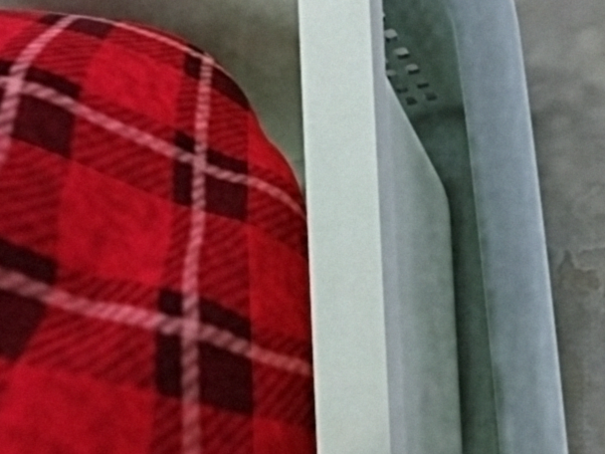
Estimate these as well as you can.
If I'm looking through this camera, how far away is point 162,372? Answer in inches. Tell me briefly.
3.4 inches or so.
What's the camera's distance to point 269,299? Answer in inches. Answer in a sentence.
It's 4.1 inches away.
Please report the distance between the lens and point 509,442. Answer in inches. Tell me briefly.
About 5.1 inches from the camera.
